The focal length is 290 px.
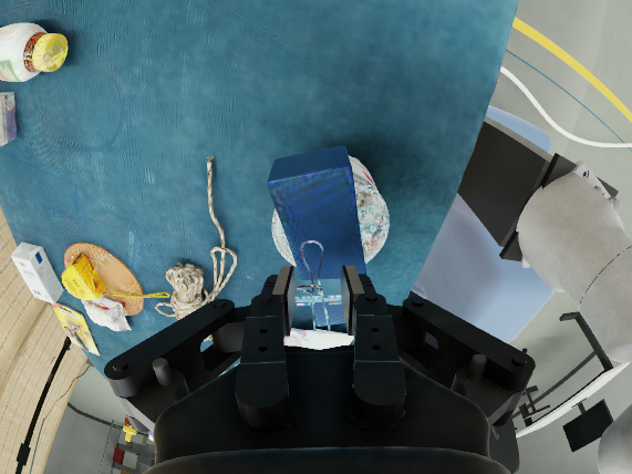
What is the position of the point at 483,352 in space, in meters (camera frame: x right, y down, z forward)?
(0.051, 0.036, 0.074)

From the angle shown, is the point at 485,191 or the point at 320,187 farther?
the point at 485,191

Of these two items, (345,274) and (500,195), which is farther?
(500,195)

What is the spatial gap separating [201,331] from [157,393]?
0.092 ft

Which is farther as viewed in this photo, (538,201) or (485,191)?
(485,191)

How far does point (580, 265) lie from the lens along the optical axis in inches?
8.89

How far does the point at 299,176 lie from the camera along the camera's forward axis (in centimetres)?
17.2

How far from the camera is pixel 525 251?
1.113 ft

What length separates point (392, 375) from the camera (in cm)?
6.1

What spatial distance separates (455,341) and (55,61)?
373 mm

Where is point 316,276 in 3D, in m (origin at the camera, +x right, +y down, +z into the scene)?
(0.000, 0.031, 0.224)

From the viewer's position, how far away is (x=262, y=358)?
7.2 cm

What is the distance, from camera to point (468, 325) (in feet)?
0.296

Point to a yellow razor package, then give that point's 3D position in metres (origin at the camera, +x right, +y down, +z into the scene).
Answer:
(80, 327), at (-0.504, 0.195, 0.457)

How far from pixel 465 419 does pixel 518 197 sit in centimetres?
37.6

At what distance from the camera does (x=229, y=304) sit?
0.363 ft

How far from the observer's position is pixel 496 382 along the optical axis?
2.69 inches

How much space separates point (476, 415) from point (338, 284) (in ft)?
0.364

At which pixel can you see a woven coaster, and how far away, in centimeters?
(120, 284), 37.8 centimeters
